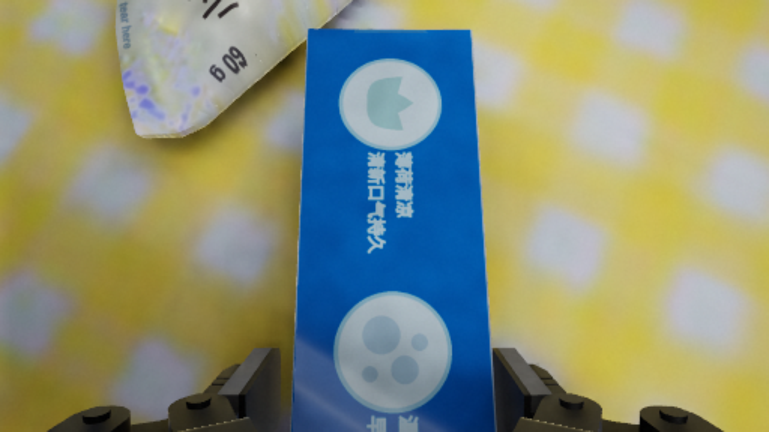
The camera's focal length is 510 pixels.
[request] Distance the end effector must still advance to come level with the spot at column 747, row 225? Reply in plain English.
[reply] Only counting the approach direction, the spot at column 747, row 225 is forward of the fingertip plane by 1.7 in.
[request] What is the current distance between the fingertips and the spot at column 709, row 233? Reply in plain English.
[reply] Right now, the spot at column 709, row 233 is 5.3 in from the gripper tips.
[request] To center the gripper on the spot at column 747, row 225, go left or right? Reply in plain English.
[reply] To center on the spot at column 747, row 225, the arm must translate right.
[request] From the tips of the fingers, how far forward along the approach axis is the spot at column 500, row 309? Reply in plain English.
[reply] Measured along the approach axis, the fingertips are short of the spot at column 500, row 309 by 1.2 in.
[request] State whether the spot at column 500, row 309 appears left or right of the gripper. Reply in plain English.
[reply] Aligning the TCP with the spot at column 500, row 309 requires a shift to the right.
